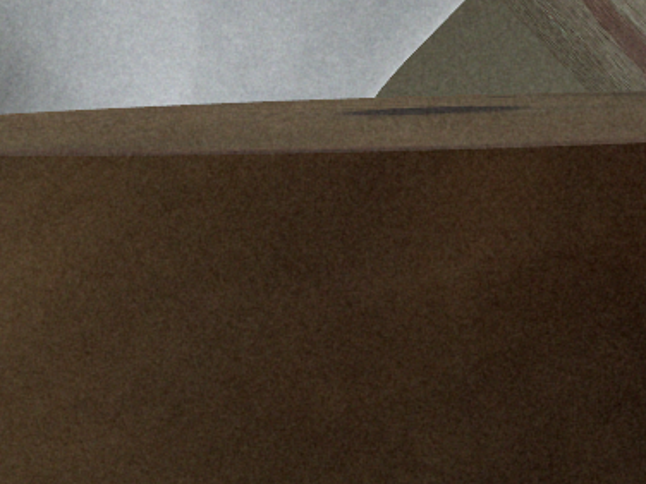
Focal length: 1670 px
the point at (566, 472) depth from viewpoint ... 3.6 cm
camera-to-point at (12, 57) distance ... 28.7 cm
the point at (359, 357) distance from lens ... 3.8 cm
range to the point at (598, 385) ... 3.7 cm
